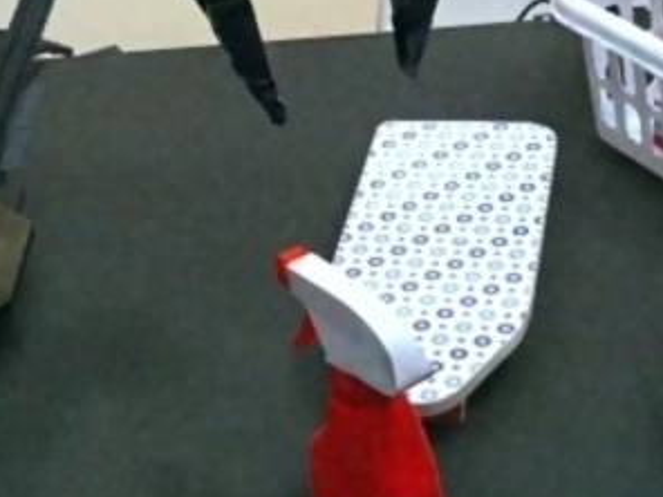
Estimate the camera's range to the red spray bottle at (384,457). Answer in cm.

approximately 77.4 cm

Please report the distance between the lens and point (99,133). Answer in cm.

approximately 119.0 cm

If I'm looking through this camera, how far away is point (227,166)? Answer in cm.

approximately 113.5 cm

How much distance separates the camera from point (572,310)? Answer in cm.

approximately 96.5 cm

